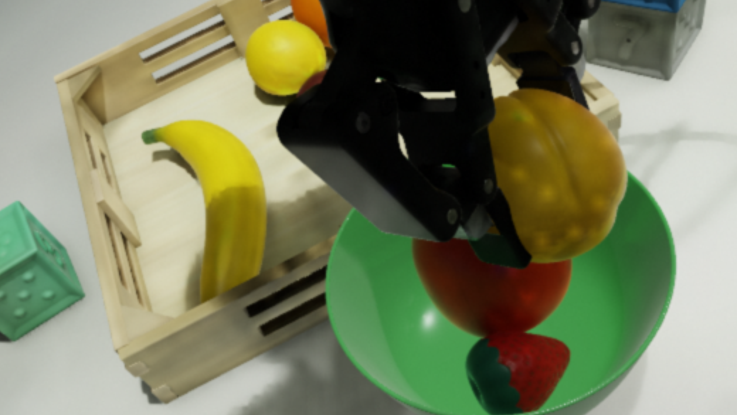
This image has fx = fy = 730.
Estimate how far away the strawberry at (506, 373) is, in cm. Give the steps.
True size ≈ 4.5 cm
Edges: (466, 373), (563, 373)
Size in the image = 563 − 466 = 97 px
Depth = focal length × true size ÷ size in the image = 730 × 4.5 ÷ 97 = 33.9 cm
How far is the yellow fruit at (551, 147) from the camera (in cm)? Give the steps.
True size ≈ 6.0 cm
Edges: (528, 89), (592, 249)
Size in the image = √((592 − 528)² + (249 − 89)²) = 172 px
Depth = focal length × true size ÷ size in the image = 730 × 6.0 ÷ 172 = 25.5 cm
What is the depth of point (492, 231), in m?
0.26
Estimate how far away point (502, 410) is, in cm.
33.2
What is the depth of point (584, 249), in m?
0.26
